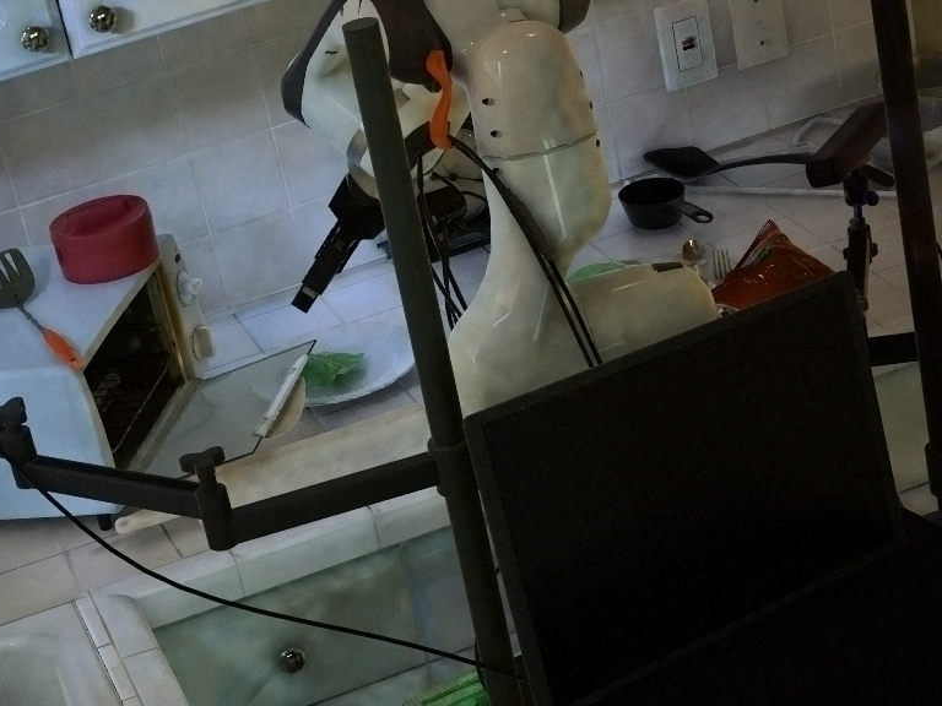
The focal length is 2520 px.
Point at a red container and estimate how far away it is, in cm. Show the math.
Position in the image: (91, 248)
Opposite edges: (56, 253), (154, 225)
Size in the image = √((154 - 56)² + (253 - 225)²) = 102 px
Real size ≈ 11.8 cm
Depth = focal length × real size / size in the image = 2520 × 11.8 / 102 = 291.5 cm
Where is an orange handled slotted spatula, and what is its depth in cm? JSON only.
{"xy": [19, 293], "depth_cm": 290.2}
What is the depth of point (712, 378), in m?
2.01
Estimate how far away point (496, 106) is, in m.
2.23
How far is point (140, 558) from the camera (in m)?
2.72
